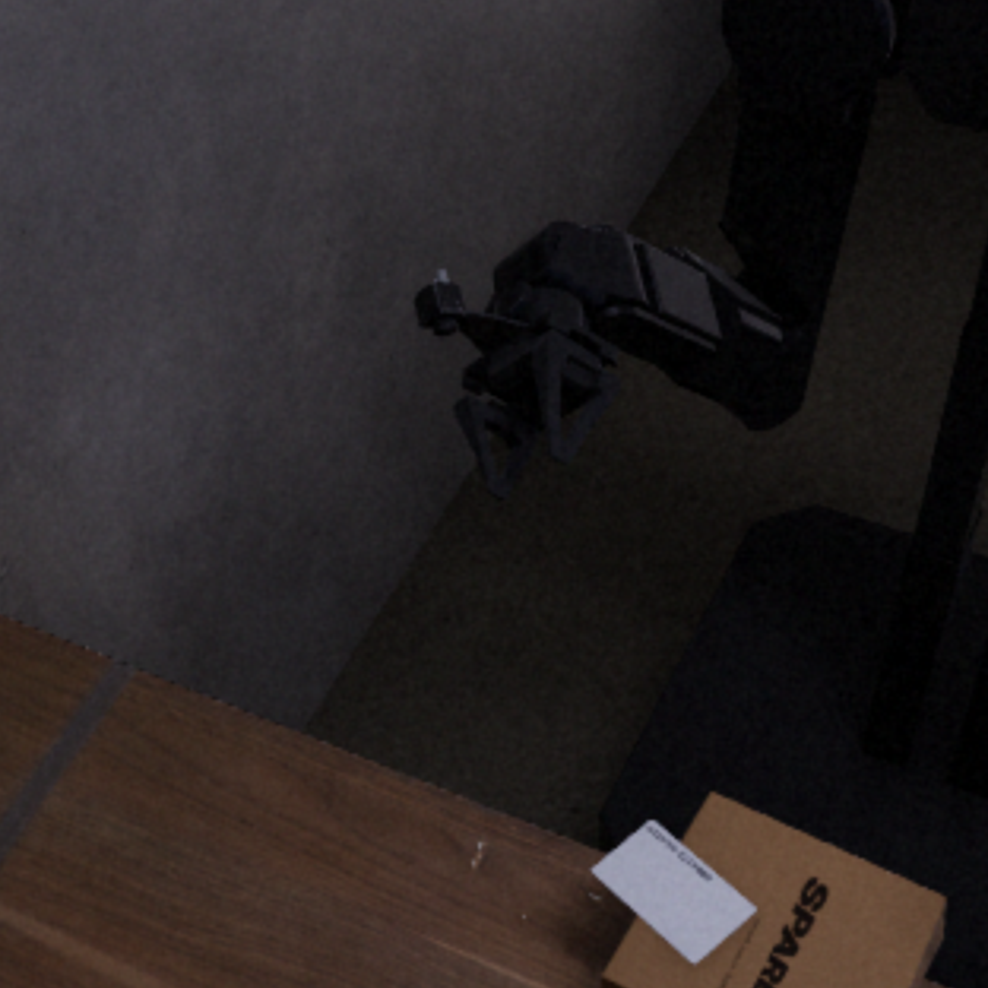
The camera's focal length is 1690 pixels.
1. How long would the white card located at [660, 869] be if I held it up to a ruler (cm)? A rough figure will do.
9 cm
2. Checking: how far is the white card located at [660, 869] from the brown cardboard package located at [856, 967] (cm)? A rough figure will do.
13 cm
3. What's the range from the camera to the white card located at [660, 869] (cm)? A rough figure will do.
104 cm
